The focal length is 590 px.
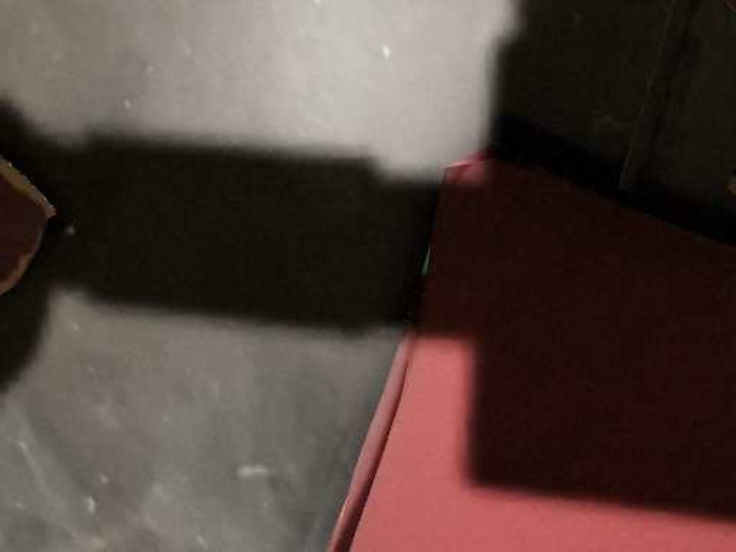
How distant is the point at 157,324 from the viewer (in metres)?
0.20

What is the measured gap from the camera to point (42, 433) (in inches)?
8.42

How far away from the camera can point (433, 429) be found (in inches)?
7.27

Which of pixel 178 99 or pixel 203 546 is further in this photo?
pixel 203 546

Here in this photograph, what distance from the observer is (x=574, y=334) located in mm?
173

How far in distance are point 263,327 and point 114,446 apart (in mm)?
74

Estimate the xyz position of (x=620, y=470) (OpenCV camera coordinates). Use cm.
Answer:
(7.8, 6.1, 18.2)

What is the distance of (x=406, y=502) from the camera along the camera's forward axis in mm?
191

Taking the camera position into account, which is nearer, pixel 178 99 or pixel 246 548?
pixel 178 99

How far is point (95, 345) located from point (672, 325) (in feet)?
0.61

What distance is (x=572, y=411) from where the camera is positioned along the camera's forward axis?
17.9cm

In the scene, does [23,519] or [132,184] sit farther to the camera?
[23,519]

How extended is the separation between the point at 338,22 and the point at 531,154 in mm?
68

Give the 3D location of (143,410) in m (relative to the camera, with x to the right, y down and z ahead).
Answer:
(-0.079, 0.047, 0.207)

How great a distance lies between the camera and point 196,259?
0.19m

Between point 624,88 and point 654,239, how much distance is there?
0.144 ft

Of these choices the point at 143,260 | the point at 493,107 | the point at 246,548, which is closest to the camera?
the point at 493,107

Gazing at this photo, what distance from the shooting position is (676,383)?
17.3 cm

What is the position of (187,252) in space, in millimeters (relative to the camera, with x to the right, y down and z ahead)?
(-59, -8, 192)

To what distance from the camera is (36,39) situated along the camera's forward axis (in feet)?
0.60

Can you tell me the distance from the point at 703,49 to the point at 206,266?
16.0 centimetres

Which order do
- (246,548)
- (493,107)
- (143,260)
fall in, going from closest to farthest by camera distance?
(493,107) < (143,260) < (246,548)

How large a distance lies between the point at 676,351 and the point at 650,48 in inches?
3.40
